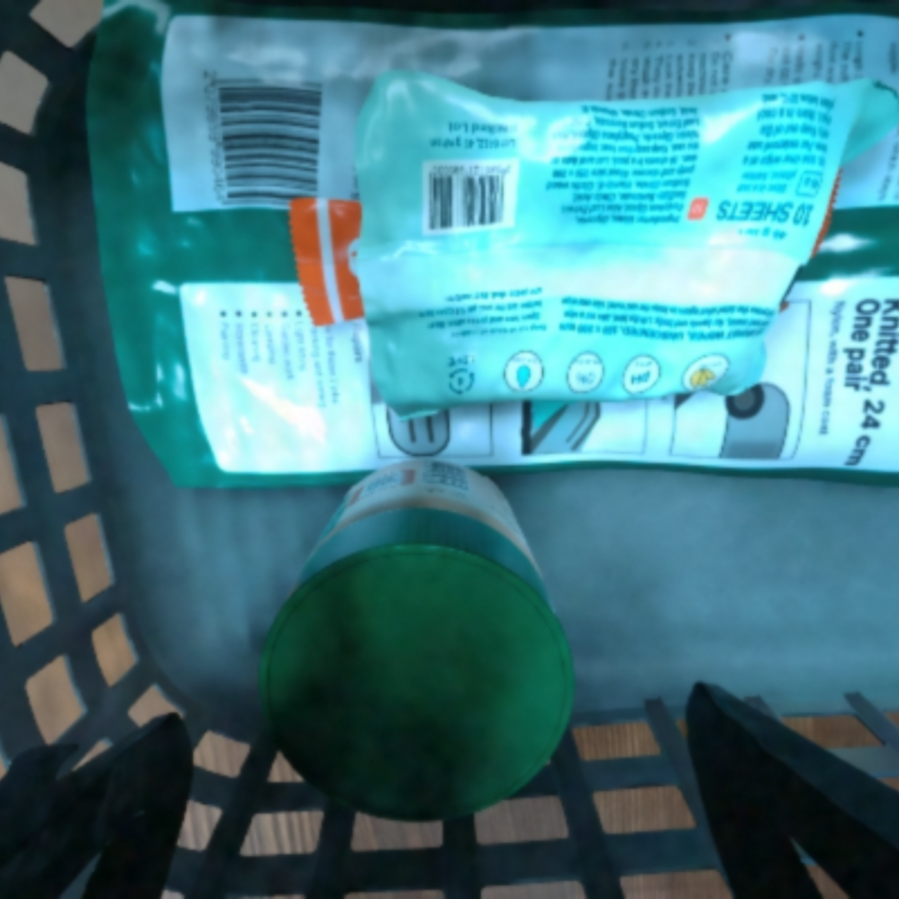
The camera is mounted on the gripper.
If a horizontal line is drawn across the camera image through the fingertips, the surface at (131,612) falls above it.
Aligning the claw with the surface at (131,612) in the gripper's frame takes 102 millimeters to the left and 24 millimeters down.
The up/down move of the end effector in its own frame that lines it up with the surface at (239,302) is 78 millimeters up.
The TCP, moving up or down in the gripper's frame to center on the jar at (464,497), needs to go 29 millimeters up.
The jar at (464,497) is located 52 millimeters from the end effector's fingertips.
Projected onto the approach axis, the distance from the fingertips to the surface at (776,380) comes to 78 millimeters.
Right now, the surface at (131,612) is 128 millimeters from the gripper tips.
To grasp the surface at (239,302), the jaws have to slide left.
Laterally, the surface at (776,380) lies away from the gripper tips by 109 millimeters to the right.
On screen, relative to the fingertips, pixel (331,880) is lower.
